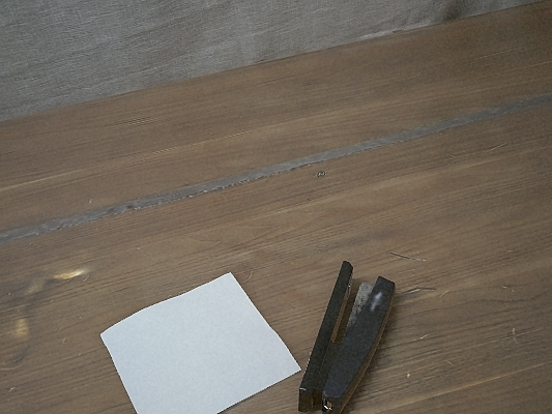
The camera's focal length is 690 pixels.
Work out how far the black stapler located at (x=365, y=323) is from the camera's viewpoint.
Close to 63.6 centimeters.
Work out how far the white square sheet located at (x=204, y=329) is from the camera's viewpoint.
Close to 68.7 centimeters.
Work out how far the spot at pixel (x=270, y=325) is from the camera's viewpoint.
Close to 68.5 centimeters.
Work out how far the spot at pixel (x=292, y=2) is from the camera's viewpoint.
Close to 102.4 centimeters.
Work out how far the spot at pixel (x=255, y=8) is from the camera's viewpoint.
Close to 101.6 centimeters.
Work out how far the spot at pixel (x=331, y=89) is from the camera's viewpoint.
Close to 99.5 centimeters.
